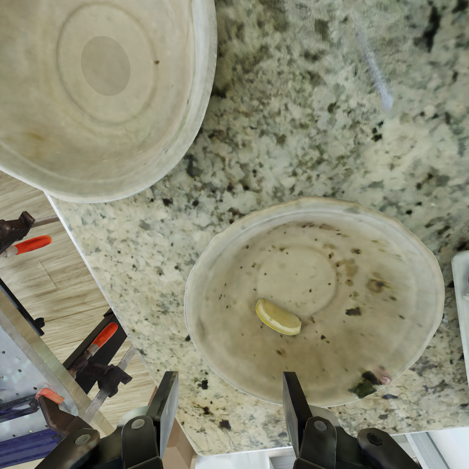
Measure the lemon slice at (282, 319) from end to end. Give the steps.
Real size ≈ 5.4 cm
Opposite edges: (255, 306), (300, 329)
Size in the image = √((300 - 255)² + (329 - 306)²) = 51 px
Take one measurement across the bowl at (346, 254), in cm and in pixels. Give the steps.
Real size ≈ 20.4 cm
Opposite edges: (184, 294), (443, 308)
Size in the image = √((443 - 184)² + (308 - 294)²) = 259 px
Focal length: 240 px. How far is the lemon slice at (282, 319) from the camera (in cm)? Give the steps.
Distance from the camera = focal length × real size / size in the image = 240 × 5.4 / 51 = 25.4 cm
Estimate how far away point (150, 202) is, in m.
0.242
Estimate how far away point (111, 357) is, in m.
0.574
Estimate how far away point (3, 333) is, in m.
0.362
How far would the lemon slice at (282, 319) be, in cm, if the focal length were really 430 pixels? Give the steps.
Distance from the camera = focal length × real size / size in the image = 430 × 5.4 / 51 = 45.5 cm
